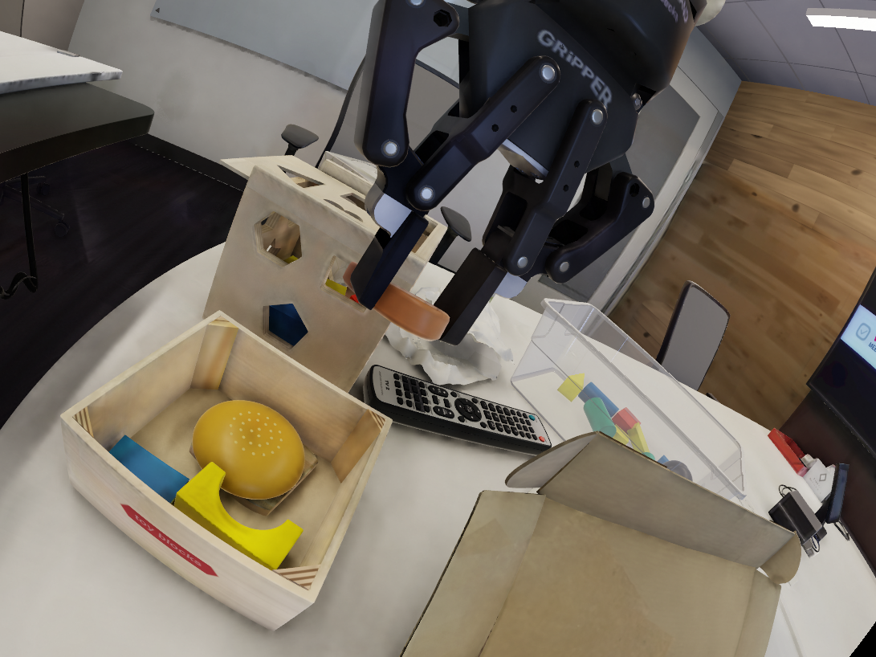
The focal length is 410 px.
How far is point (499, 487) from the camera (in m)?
0.320
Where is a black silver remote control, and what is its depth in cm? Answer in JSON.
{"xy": [417, 397], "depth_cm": 34.3}
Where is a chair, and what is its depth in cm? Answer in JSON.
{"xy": [688, 361], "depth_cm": 136.3}
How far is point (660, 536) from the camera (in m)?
0.168
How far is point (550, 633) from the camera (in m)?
0.132
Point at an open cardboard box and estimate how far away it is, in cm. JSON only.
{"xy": [673, 603], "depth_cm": 14.7}
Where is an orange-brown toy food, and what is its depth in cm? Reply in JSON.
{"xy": [428, 316], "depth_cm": 13.1}
